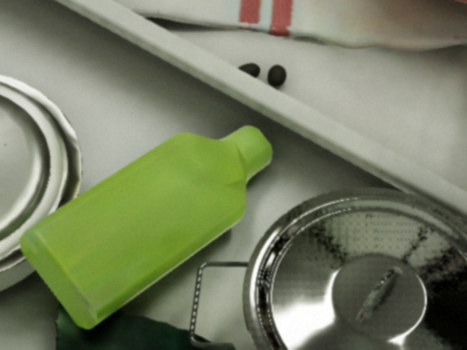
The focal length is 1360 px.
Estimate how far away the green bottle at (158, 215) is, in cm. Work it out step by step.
Real span ≈ 4.3 cm
Opposite edges: (123, 167), (189, 257)
Span in pixels = √((189 − 123)² + (257 − 167)²) = 112 px
Distance from the camera = focal length × real span / span in pixels = 1360 × 4.3 / 112 = 52.2 cm
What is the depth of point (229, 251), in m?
0.549
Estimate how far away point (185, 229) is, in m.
0.524
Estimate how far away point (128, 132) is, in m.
0.581
